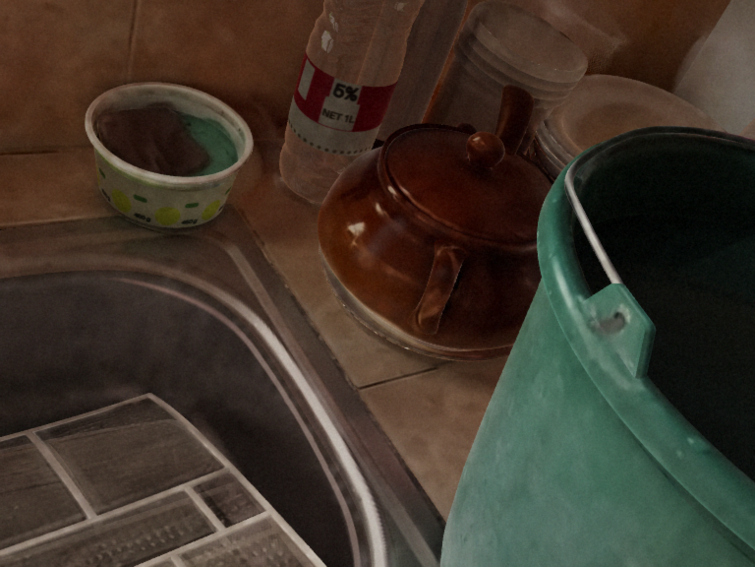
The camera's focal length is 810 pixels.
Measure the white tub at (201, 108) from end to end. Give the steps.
Real span ~ 12.4 cm
Edges: (85, 114), (231, 187)
Apparent span = sqrt((231 - 85)**2 + (187 - 114)**2) = 163 px
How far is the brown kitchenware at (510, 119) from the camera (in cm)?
68.3
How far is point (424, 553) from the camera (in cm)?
51.0
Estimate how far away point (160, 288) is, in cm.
63.5
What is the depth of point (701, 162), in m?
0.432
